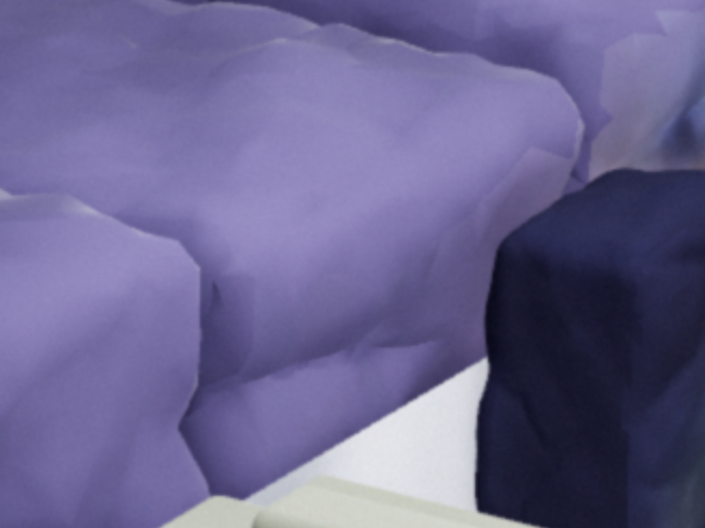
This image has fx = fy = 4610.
Need depth of point x=409, y=192 from the camera. (Unit: feet) Answer in a sentence.
Answer:
The picture puts point x=409, y=192 at a depth of 13.8 feet.
Please estimate how far point x=409, y=192 lies from point x=540, y=243. (Unit: feet) Answer in a sentence.
Answer:
The distance of point x=409, y=192 from point x=540, y=243 is about 0.4 feet.
Camera distance of point x=136, y=325 (feet)? Answer in a sentence.
Answer:
From the viewpoint of this photo, point x=136, y=325 is 12.6 feet away.
Estimate the camera's range to point x=568, y=226. (Unit: feet) Answer in a sentence.
Answer:
Point x=568, y=226 sits 14.0 feet from the camera.
How far from the camera would you say point x=18, y=423 is (feet)? Answer in a sentence.
Answer:
Point x=18, y=423 is at a depth of 12.1 feet.
Tell me how far into the scene point x=540, y=243 sits, measured from the camera. (Unit: feet) Answer in a sentence.
Answer:
In this image, the depth of point x=540, y=243 is roughly 13.9 feet.
Where along the depth axis is point x=301, y=119, counting from the camera (feet)? Answer in a sentence.
Answer:
Seen from the camera, point x=301, y=119 lies at a depth of 13.9 feet.
